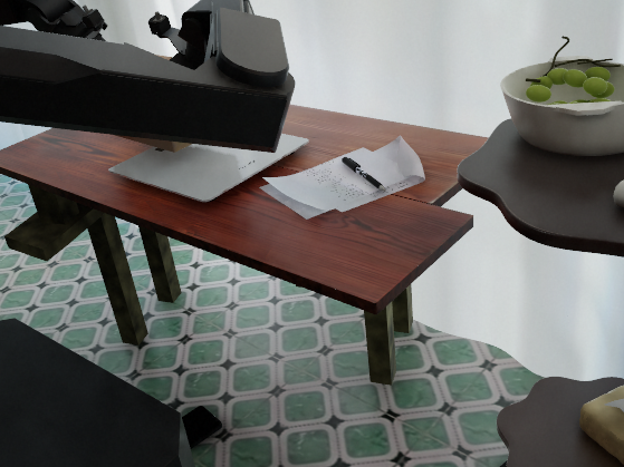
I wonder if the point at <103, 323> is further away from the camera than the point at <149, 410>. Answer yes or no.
yes
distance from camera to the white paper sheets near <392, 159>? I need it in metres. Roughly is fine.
1.16 meters
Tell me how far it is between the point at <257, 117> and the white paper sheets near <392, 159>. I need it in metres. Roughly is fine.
0.47 meters
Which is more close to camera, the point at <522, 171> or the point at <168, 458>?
the point at <522, 171>
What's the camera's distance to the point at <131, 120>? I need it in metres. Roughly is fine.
0.71 meters
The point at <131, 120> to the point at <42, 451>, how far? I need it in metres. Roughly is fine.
0.59 meters
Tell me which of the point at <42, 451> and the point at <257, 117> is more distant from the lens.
the point at <42, 451>
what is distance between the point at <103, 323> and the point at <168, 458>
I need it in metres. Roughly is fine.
0.79 meters
